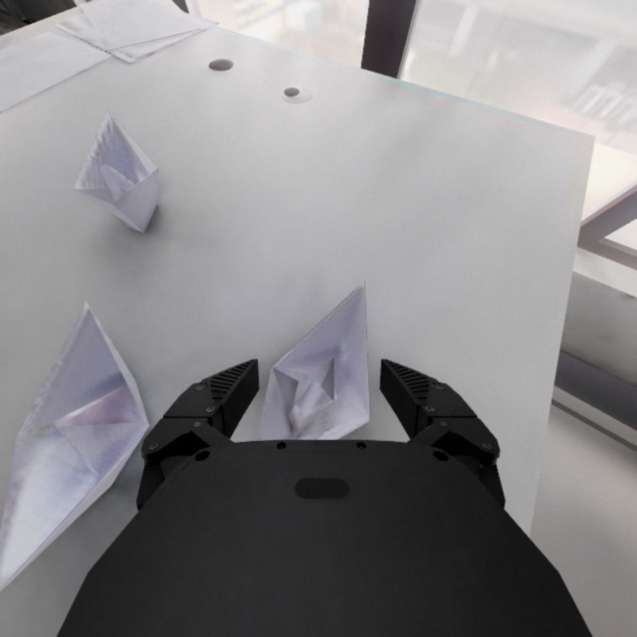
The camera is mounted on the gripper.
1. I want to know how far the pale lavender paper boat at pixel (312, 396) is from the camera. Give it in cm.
approx. 16 cm
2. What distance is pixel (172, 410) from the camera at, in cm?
approx. 11 cm
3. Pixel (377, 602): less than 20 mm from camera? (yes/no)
no
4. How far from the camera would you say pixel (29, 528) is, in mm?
approx. 132 mm
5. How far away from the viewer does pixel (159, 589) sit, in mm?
approx. 34 mm
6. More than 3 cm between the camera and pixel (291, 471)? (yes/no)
yes
